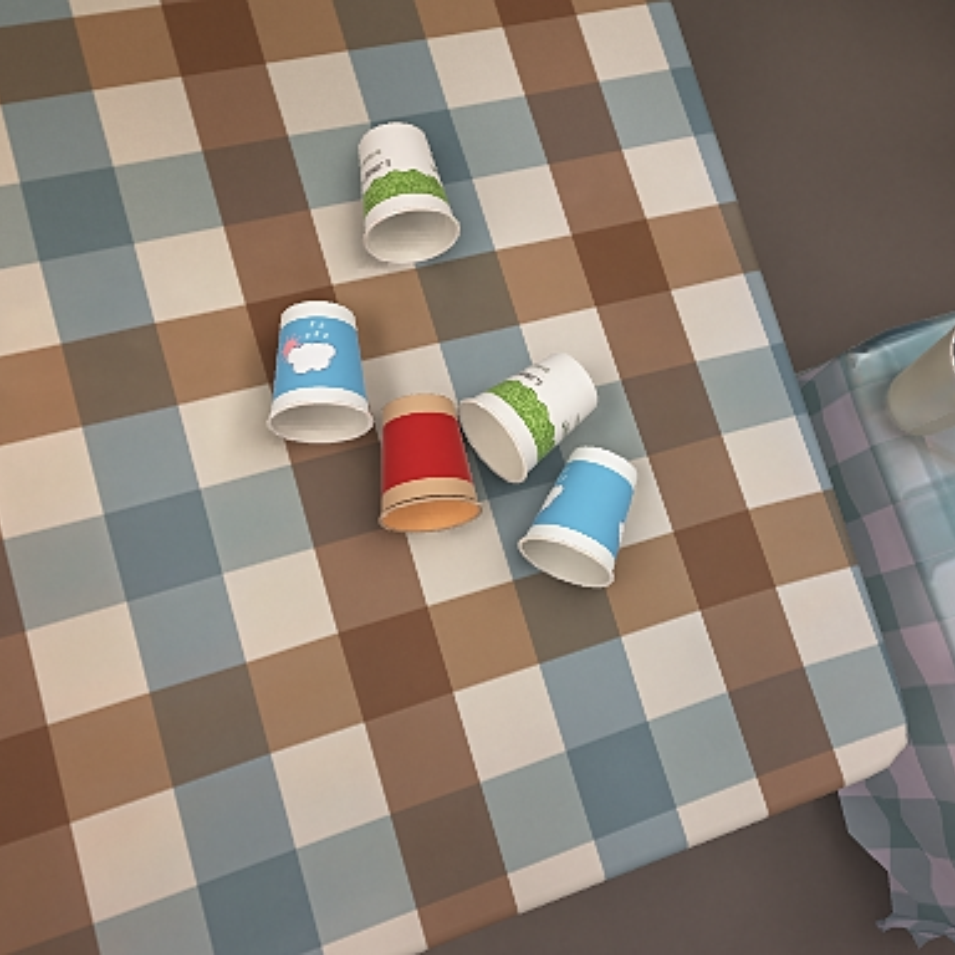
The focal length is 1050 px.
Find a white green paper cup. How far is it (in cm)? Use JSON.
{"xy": [414, 225], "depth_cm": 80.6}
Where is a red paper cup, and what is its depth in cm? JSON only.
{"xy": [424, 451], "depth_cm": 70.7}
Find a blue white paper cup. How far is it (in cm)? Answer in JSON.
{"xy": [603, 481], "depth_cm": 73.3}
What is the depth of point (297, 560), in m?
0.733
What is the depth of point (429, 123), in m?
0.831
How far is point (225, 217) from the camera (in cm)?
78.0
